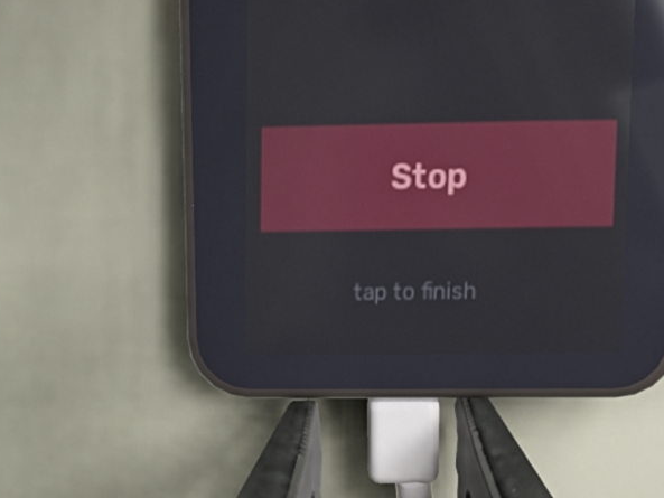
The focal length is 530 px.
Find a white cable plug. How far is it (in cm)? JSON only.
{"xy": [408, 445], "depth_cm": 9.4}
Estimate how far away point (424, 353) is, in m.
0.09
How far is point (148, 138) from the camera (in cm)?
10.8
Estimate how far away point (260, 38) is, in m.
0.09
